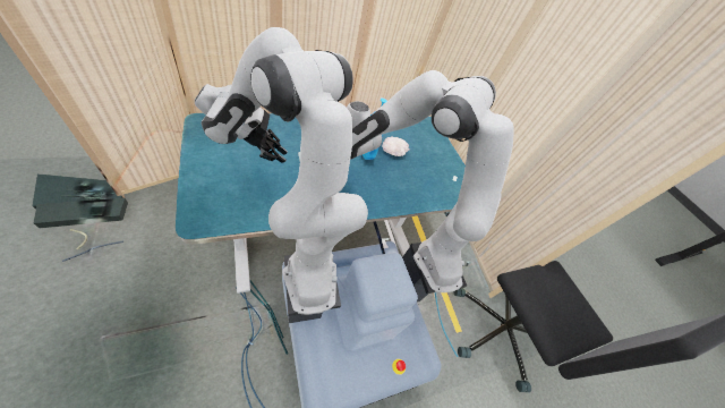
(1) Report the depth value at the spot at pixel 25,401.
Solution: 117 cm
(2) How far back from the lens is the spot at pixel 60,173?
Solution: 180 cm
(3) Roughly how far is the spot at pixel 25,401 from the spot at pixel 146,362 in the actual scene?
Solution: 41 cm
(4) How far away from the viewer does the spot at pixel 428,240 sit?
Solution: 109 cm
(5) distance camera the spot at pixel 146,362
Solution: 134 cm
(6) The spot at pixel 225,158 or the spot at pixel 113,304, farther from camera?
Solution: the spot at pixel 113,304
